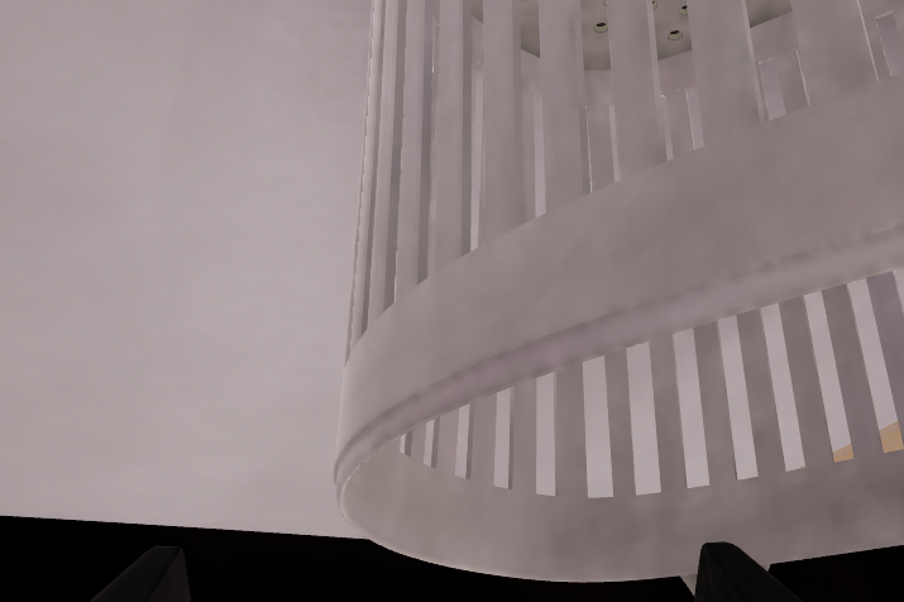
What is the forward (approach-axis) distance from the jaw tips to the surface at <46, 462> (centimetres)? around 25.4 centimetres
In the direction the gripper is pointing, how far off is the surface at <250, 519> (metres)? around 0.308 metres
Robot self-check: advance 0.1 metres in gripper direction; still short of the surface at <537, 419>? yes
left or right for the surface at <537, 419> right
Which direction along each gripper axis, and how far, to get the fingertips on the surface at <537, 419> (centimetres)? right by 3.5 centimetres; down by 14.5 centimetres; forward by 22.8 centimetres
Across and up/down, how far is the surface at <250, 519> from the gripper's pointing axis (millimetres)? left by 86 millimetres; down by 258 millimetres
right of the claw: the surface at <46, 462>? no
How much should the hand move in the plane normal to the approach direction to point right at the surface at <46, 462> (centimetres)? left by 15.1 centimetres; down by 18.3 centimetres
